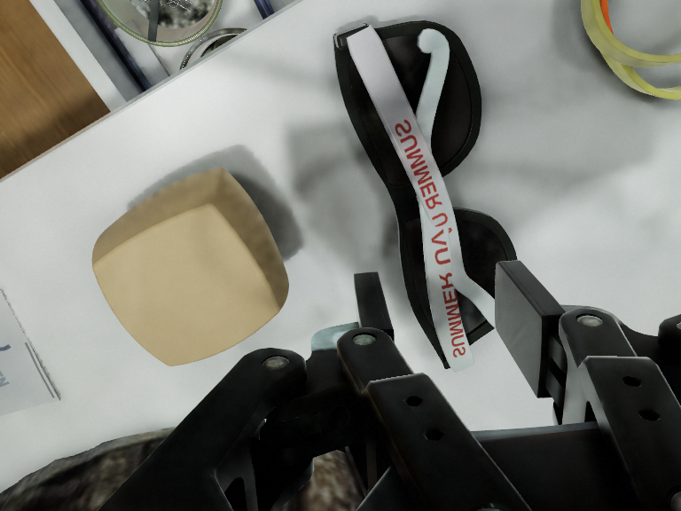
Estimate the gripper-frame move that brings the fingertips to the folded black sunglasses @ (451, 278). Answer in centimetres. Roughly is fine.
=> right 2 centimeters, then down 2 centimeters, then forward 5 centimeters
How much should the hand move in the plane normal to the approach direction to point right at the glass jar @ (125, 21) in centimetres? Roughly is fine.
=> left 15 centimeters, then up 7 centimeters
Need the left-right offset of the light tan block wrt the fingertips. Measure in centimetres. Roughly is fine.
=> left 8 centimeters
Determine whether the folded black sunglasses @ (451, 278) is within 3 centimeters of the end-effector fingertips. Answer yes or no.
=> no
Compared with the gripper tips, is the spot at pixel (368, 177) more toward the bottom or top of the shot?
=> top
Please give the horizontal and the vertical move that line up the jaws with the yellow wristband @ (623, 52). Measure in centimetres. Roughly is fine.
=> right 7 centimeters, then up 6 centimeters
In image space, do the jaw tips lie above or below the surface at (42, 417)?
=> above
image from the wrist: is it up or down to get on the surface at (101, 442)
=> down
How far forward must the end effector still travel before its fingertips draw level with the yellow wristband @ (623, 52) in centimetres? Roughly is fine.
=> ~6 centimeters
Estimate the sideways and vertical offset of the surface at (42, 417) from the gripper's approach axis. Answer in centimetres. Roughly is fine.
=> left 16 centimeters, then down 9 centimeters
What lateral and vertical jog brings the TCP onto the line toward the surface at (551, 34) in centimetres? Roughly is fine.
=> right 5 centimeters, then up 7 centimeters
